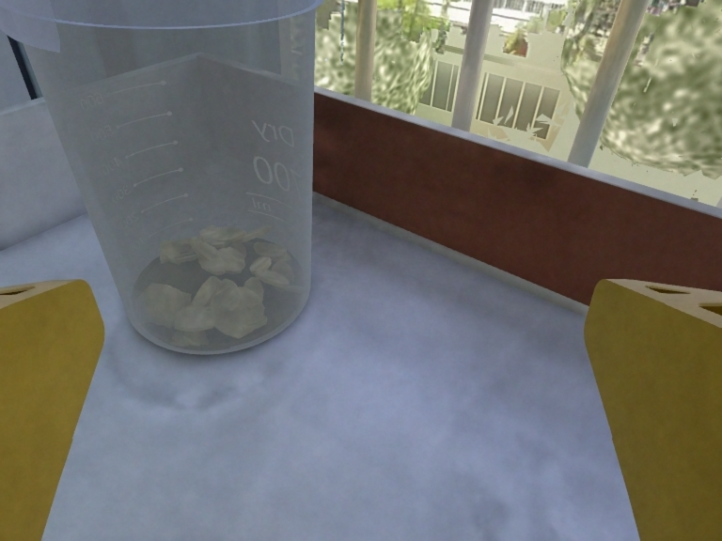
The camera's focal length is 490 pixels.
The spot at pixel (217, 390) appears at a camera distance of 192 mm.
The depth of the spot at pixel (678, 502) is 68 mm.
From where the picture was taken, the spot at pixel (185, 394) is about 190 mm away.
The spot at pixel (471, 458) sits 176 mm from the camera.
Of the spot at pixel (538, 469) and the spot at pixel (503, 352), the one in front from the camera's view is the spot at pixel (538, 469).
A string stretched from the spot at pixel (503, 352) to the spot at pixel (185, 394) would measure 134 mm.
